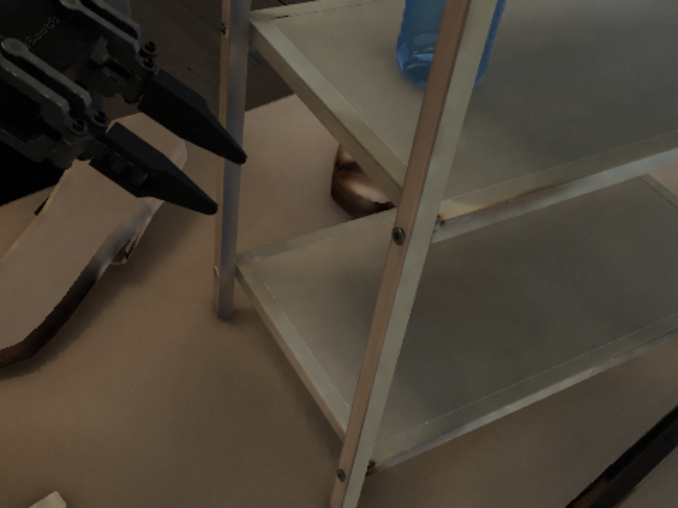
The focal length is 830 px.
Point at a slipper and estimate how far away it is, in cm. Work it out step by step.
Pixel: (88, 244)
Edge pixels: (14, 242), (87, 296)
Span in pixels = √((87 - 14)² + (296 - 242)²) = 91 px
True span ≈ 9.0 cm
Distance from the camera = focal length · true span / span in pixels = 830 · 9.0 / 91 = 82.1 cm
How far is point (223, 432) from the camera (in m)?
0.73
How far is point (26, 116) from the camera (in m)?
0.37
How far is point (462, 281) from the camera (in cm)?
79.4
